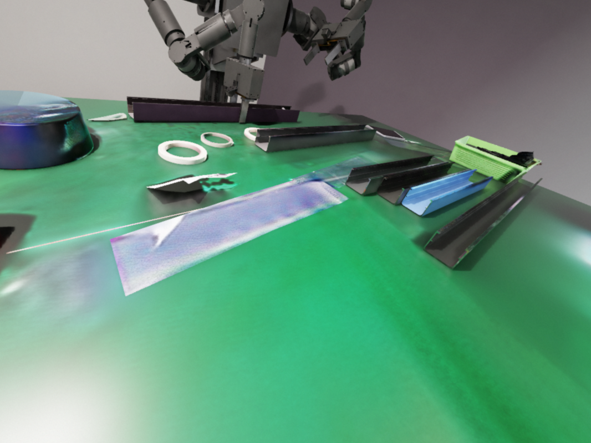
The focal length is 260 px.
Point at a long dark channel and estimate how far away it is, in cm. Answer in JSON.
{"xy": [154, 110], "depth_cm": 69.9}
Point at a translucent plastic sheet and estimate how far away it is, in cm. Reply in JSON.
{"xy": [173, 241], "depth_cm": 37.1}
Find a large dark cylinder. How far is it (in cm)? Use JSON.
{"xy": [61, 127], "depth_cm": 44.5}
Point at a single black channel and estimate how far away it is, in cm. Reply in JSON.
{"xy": [443, 243], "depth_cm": 52.8}
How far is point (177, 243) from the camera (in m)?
0.368
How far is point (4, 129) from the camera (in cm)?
39.3
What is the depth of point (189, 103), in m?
0.801
